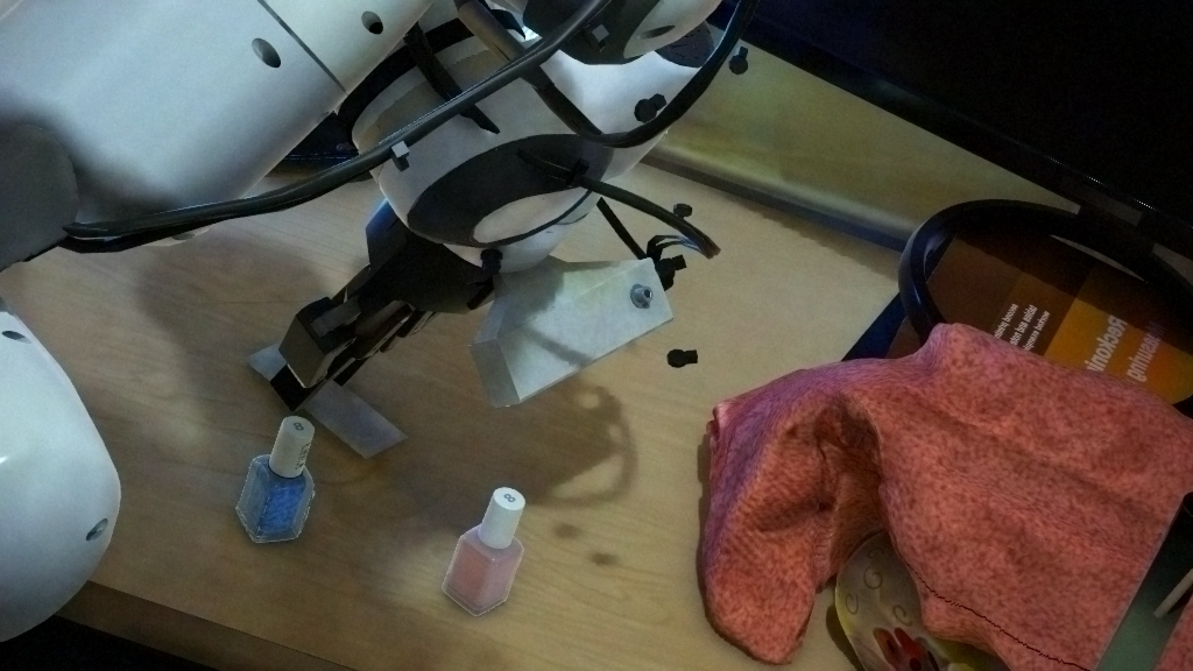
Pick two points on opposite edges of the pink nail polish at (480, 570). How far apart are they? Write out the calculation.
Real size ≈ 3.5 cm
Opposite edges: (452, 560), (512, 582)
Size in the image = √((512 - 452)² + (582 - 560)²) = 64 px
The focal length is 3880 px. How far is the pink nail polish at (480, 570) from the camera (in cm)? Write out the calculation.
Distance from the camera = focal length · real size / size in the image = 3880 · 3.5 / 64 = 212.2 cm
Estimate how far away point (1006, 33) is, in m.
2.179
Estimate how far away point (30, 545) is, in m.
1.319
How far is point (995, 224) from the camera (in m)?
2.321
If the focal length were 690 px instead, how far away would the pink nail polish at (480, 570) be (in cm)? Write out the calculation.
Distance from the camera = focal length · real size / size in the image = 690 · 3.5 / 64 = 37.7 cm
